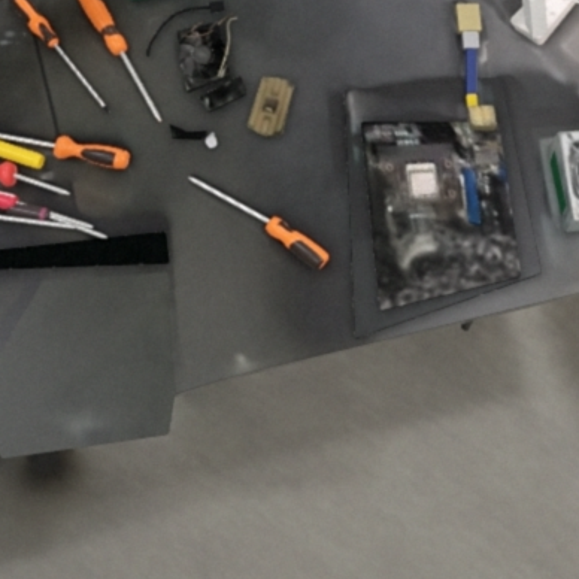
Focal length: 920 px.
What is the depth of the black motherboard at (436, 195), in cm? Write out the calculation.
Real size ~ 29.1 cm
Opposite edges: (426, 122), (450, 293)
Apparent size = sqrt((450 - 426)**2 + (293 - 122)**2) = 173 px
Distance from the camera = focal length * real size / apparent size = 920 * 29.1 / 173 = 154.8 cm
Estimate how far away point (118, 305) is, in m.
1.433
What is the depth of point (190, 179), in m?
1.481
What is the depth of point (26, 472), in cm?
207.1
